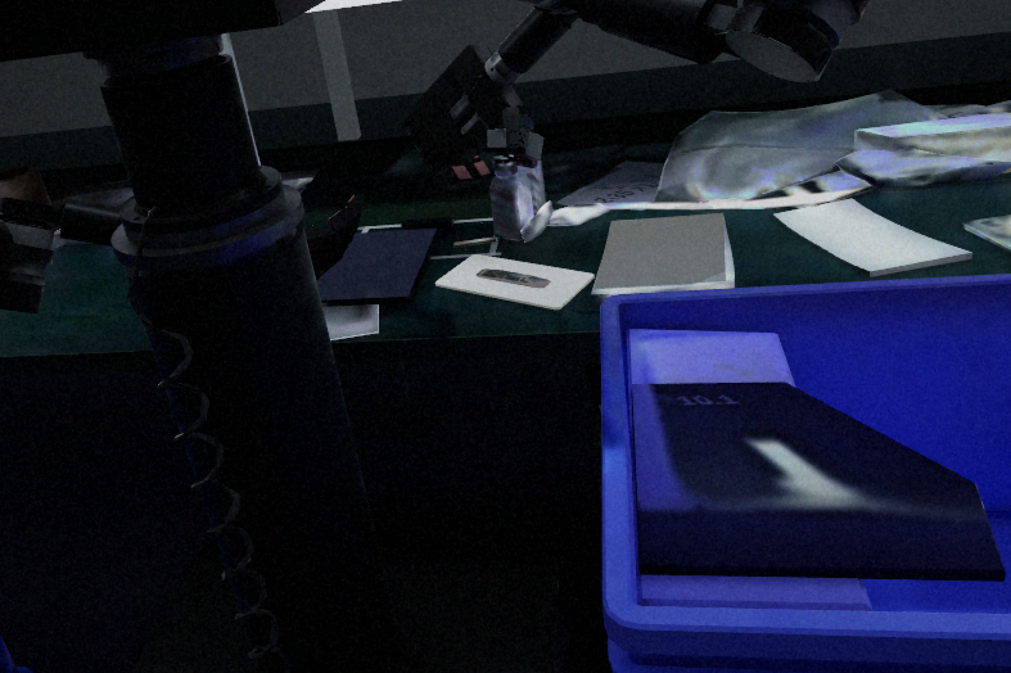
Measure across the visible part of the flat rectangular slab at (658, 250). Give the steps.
Actual size: about 15.6 cm
Edge pixels: (604, 253), (724, 247)
Apparent size = sqrt((724 - 604)^2 + (253 - 247)^2) = 120 px
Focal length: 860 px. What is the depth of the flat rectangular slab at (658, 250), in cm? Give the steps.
Depth = focal length * actual size / apparent size = 860 * 15.6 / 120 = 111.8 cm
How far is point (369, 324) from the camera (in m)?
1.122
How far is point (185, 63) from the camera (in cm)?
70.4
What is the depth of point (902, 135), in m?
1.287
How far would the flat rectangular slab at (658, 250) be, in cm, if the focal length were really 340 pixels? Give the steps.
Depth = focal length * actual size / apparent size = 340 * 15.6 / 120 = 44.2 cm
